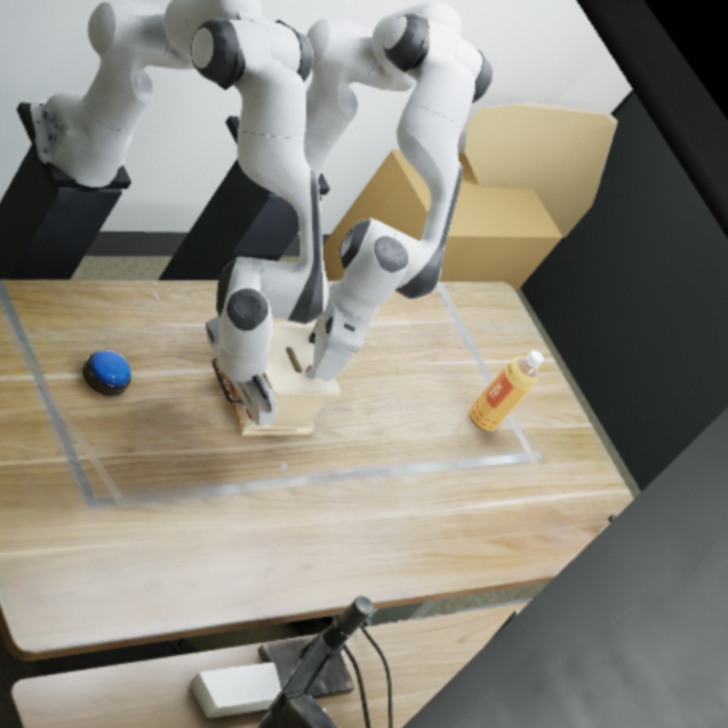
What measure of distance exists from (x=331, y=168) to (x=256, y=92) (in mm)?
1878

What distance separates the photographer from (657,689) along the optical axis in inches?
67.22

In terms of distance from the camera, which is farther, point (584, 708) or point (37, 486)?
point (37, 486)

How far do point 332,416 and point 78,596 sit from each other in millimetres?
744

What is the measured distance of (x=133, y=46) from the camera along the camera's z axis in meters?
3.221

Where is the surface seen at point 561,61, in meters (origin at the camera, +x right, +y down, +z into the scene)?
(0.535, -0.819, 4.889)

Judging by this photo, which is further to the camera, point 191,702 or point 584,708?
point 191,702

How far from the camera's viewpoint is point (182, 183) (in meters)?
4.595

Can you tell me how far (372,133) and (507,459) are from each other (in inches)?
57.07

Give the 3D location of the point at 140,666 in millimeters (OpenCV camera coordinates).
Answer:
(-354, 480, 2868)

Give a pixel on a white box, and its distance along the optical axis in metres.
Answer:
(245, 681), 2.908 metres

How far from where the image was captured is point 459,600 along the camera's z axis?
456.4 centimetres

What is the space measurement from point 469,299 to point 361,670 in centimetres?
105.2

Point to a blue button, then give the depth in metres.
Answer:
(99, 369), 3.126 metres

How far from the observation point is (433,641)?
3.230 metres

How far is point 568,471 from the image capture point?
3674mm

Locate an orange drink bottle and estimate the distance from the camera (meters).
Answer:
(501, 387), 3.537 meters

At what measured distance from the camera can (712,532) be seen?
5.403ft

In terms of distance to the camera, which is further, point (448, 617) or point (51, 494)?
point (448, 617)

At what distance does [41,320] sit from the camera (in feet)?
10.456
